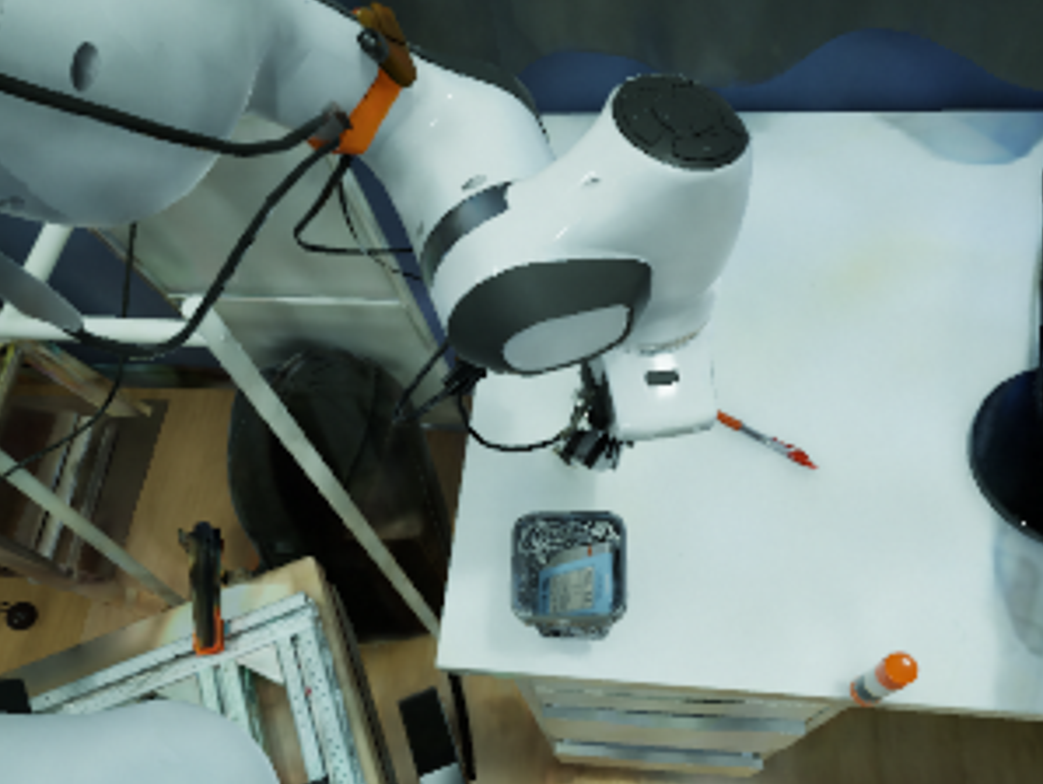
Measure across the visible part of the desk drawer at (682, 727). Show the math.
Actual span ≈ 31.6 cm
Opposite edges: (542, 719), (801, 735)
Span in pixels = sqrt((801 - 542)^2 + (735 - 719)^2) = 259 px
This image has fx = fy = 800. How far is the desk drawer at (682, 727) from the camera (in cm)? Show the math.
Distance from the camera = focal length * actual span / span in pixels = 800 * 31.6 / 259 = 97.6 cm
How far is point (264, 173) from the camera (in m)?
0.900
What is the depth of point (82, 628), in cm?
162.3
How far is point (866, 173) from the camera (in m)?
0.991
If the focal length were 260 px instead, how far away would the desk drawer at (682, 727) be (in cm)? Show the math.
Distance from the camera = focal length * actual span / span in pixels = 260 * 31.6 / 259 = 31.7 cm
